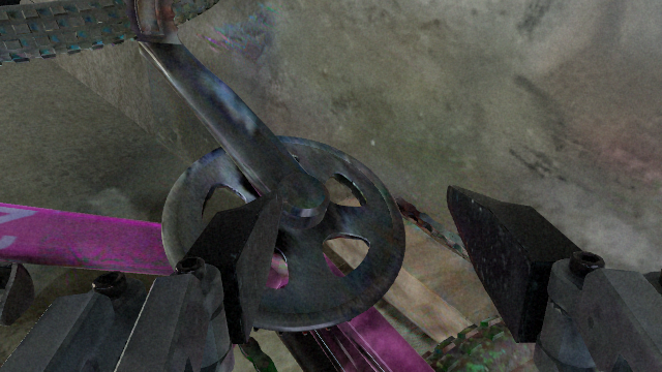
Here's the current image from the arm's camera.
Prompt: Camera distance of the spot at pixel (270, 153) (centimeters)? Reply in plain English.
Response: The distance from the camera to the spot at pixel (270, 153) is 23.6 centimeters.

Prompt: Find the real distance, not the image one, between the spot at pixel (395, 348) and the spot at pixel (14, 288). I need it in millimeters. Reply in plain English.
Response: distance from the spot at pixel (395, 348) to the spot at pixel (14, 288) is roughly 220 millimeters

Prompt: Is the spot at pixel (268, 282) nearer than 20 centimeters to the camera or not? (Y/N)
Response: N

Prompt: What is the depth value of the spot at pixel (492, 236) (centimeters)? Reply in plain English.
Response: The distance from the camera to the spot at pixel (492, 236) is 9.1 centimeters.

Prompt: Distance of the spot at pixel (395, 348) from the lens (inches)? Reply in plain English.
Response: The spot at pixel (395, 348) has a depth from the camera of 8.1 inches.

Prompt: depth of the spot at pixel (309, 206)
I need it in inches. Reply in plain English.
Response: The spot at pixel (309, 206) has a depth from the camera of 8.4 inches.

